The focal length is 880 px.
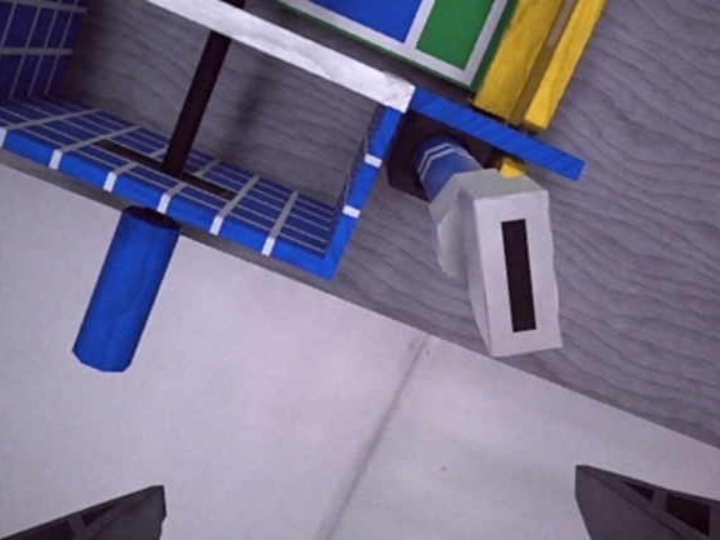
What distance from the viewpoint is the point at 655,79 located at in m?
0.249

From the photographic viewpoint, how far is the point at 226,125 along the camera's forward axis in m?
0.254

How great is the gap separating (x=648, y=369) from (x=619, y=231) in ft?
0.149

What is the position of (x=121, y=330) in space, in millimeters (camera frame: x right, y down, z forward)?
(-59, 15, 219)

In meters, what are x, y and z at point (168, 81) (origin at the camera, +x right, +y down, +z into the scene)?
(-0.054, -0.053, 0.251)

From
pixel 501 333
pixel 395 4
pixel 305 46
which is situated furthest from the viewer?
pixel 395 4

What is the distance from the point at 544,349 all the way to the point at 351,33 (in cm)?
15.2

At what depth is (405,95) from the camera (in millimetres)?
184

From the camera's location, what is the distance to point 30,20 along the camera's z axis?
0.211 m

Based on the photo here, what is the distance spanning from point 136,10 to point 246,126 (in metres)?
0.043

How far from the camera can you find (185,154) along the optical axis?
0.699ft

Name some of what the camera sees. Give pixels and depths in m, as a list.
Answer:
- light grey block [488,254]: 0.104 m
- blue goal [1,48]: 0.201 m
- blue cylinder [129,258]: 0.214 m

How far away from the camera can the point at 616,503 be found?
99mm

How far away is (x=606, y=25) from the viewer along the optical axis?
0.807ft

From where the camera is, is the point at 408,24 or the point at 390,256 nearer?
the point at 408,24

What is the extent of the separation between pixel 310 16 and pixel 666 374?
153mm

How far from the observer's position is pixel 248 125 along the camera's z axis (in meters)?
0.254

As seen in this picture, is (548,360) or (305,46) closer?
(305,46)
